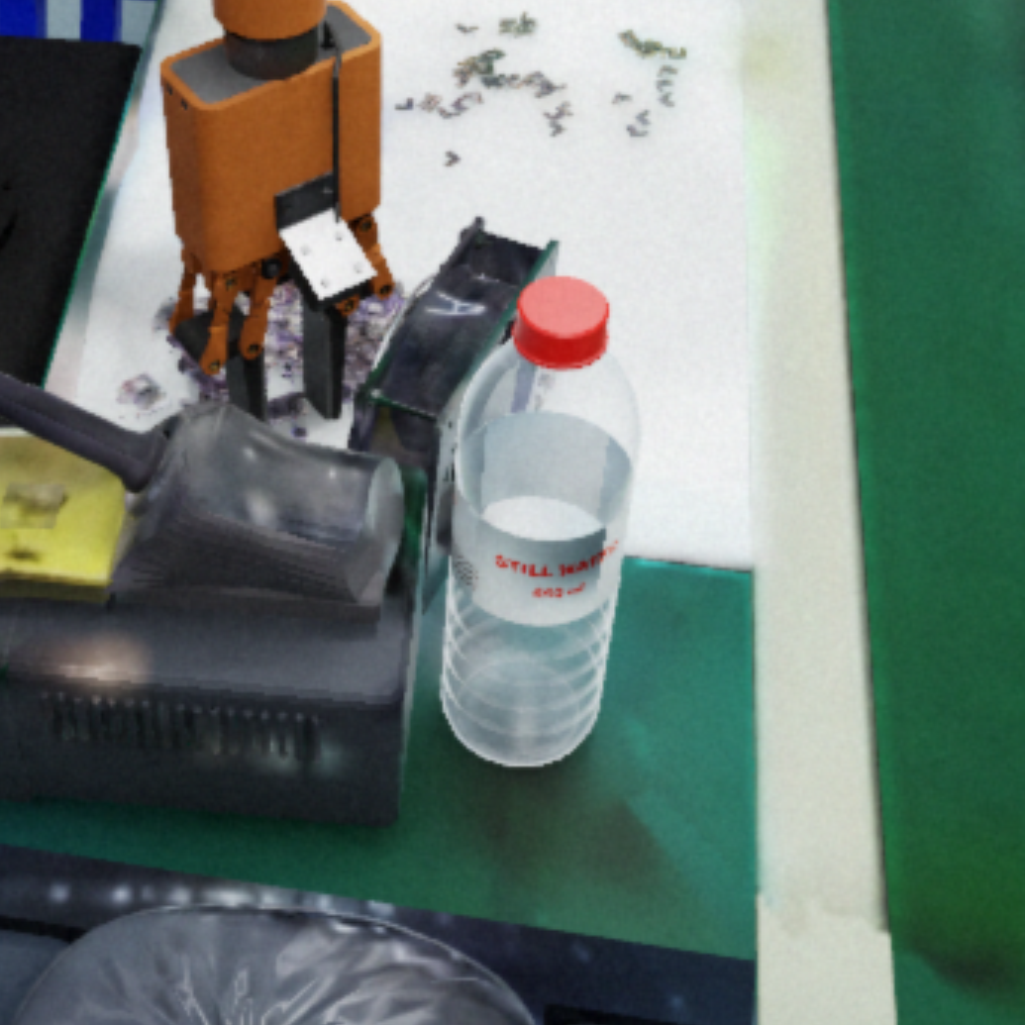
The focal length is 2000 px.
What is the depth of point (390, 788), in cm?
75.5
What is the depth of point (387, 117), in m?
1.08
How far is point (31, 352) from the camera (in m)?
1.39
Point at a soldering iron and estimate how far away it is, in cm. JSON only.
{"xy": [78, 429], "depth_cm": 70.5}
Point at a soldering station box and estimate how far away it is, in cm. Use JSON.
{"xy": [185, 744], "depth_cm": 74.2}
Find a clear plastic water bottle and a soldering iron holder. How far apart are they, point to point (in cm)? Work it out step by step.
Clear plastic water bottle: pixel (545, 438), depth ≈ 66.5 cm
Soldering iron holder: pixel (224, 542), depth ≈ 69.6 cm
Offset across the image ≈ 11.4 cm
Depth offset = 69.6 − 66.5 = 3.1 cm
Straight-line distance = √(offset across the image² + depth offset²) = √(11.4² + 3.1²) = 11.8 cm
